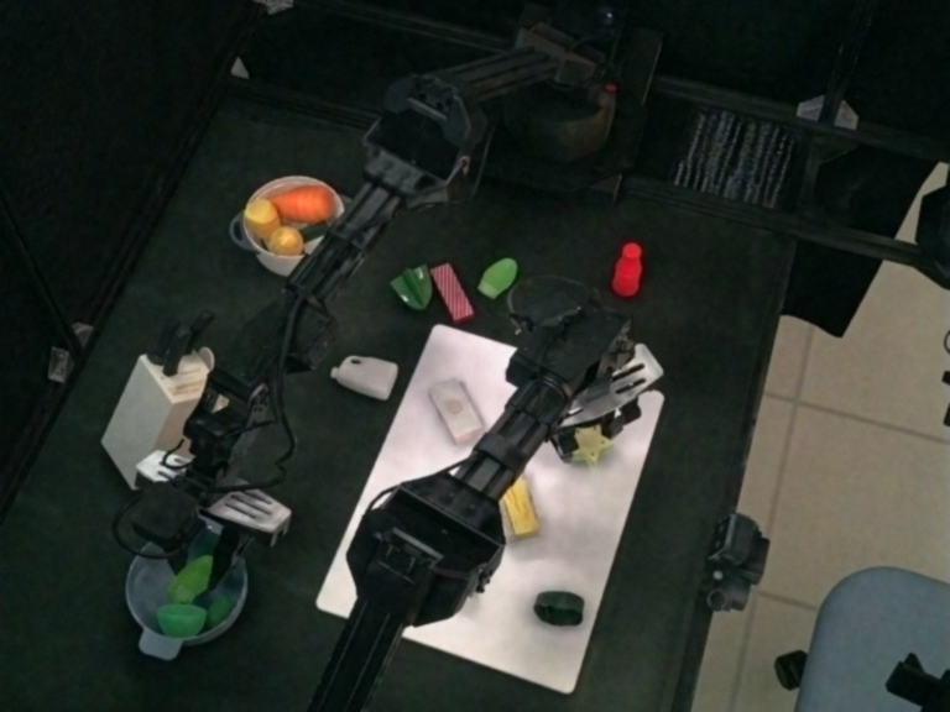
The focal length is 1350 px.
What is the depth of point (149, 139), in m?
1.58
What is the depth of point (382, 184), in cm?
128.8
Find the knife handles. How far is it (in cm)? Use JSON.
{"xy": [179, 343], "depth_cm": 133.8}
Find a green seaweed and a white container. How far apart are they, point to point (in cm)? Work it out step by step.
Green seaweed: pixel (556, 611), depth ≈ 136.5 cm
White container: pixel (380, 386), depth ≈ 147.7 cm
Difference in the image plane ≈ 29.3 cm
Depth difference = 147.7 − 136.5 = 11.2 cm
Total distance = √(difference in the image plane² + depth difference²) = √(29.3² + 11.2²) = 31.4 cm
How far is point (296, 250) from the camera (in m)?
1.53
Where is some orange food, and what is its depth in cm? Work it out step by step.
Position in the image: (291, 204)
Opposite edges: (299, 186), (299, 223)
Span in the image = 223 − 186 = 37 px
Physical span ≈ 4.2 cm
Depth = focal length × physical span / span in the image = 1350 × 4.2 / 37 = 153.2 cm
